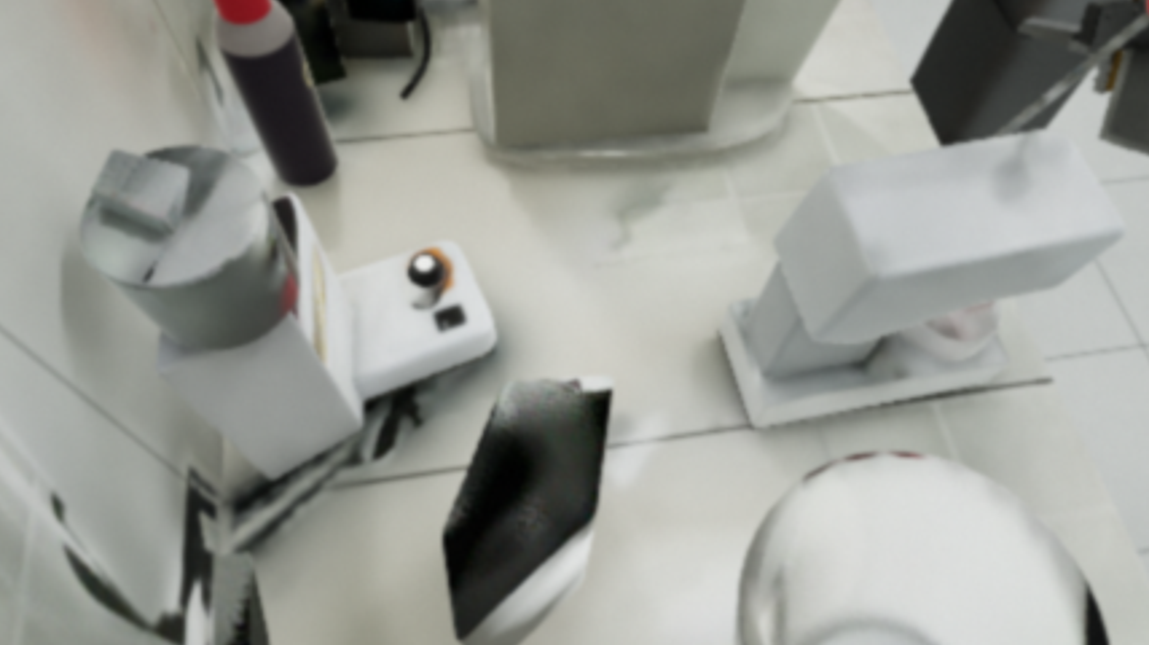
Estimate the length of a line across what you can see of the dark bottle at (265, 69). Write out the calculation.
Actual size ≈ 5.0 cm
Edge pixels: (234, 80), (304, 56)
Size in the image = sqrt((304 - 234)^2 + (80 - 56)^2) = 74 px
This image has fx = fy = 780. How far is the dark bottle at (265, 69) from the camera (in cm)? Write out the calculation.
Distance from the camera = focal length * actual size / size in the image = 780 * 5.0 / 74 = 52.7 cm
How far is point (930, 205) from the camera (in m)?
0.413
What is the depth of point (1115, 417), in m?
1.603
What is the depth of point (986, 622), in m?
0.318
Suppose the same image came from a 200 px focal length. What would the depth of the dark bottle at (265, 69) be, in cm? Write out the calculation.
Distance from the camera = focal length * actual size / size in the image = 200 * 5.0 / 74 = 13.5 cm
